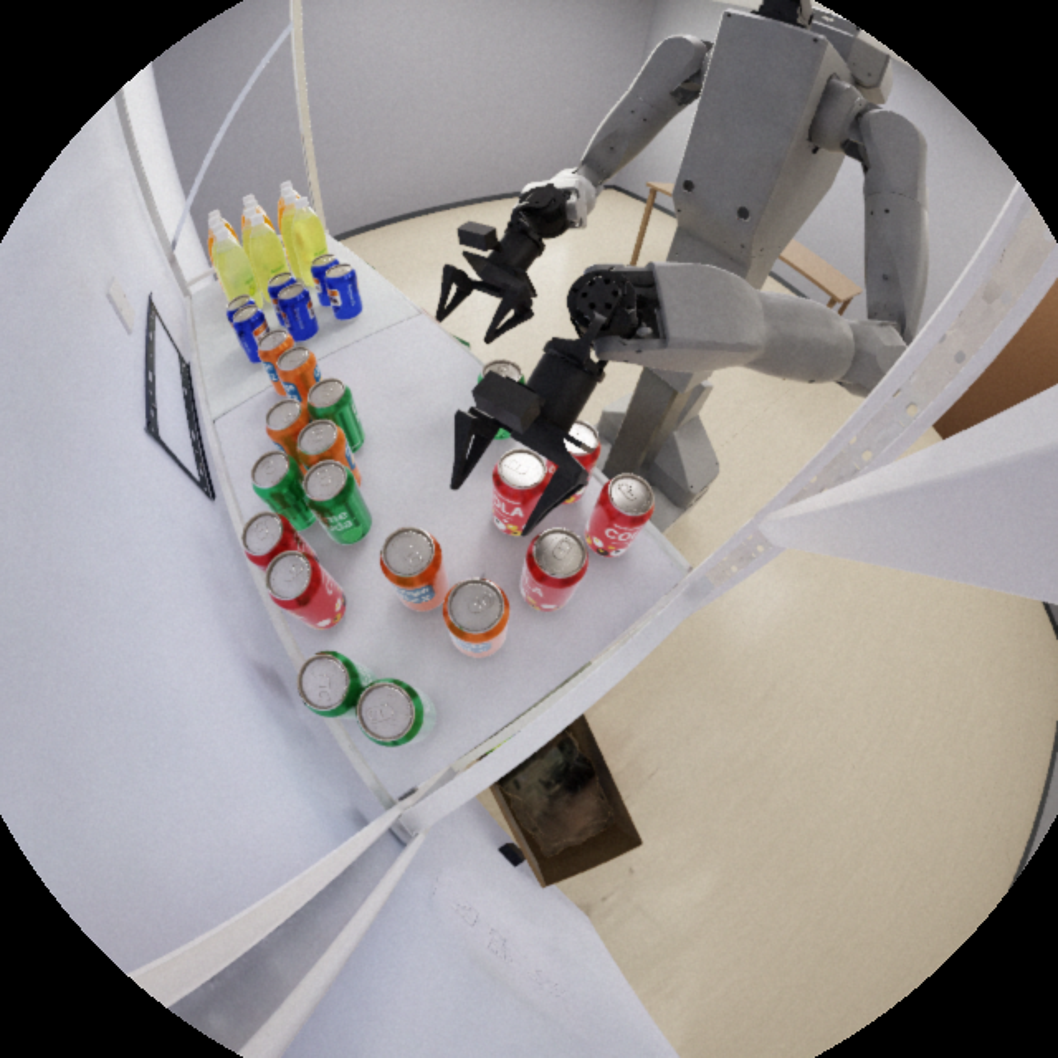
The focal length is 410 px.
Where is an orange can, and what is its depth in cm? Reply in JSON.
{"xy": [414, 574], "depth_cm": 38.8}
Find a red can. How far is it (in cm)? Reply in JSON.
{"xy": [552, 579], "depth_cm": 40.7}
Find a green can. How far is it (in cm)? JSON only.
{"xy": [384, 698], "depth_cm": 33.6}
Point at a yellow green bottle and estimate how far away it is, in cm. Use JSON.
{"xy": [270, 252], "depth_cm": 64.4}
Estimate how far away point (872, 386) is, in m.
0.39
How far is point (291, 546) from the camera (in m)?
0.41
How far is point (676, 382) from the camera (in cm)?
94.4
